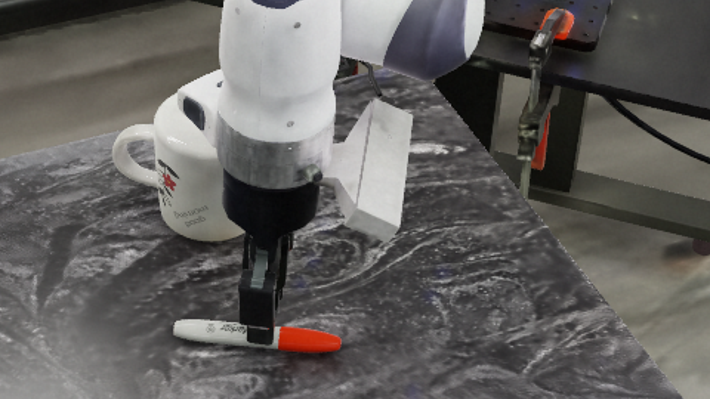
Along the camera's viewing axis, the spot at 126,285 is 1.62 metres out.
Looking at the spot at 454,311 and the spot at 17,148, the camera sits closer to the spot at 454,311.
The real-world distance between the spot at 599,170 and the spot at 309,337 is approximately 1.82 metres.
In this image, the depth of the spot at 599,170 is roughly 3.32 metres.
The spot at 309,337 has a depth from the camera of 1.56 metres.
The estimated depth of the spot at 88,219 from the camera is 1.68 metres.
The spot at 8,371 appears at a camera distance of 1.54 metres.
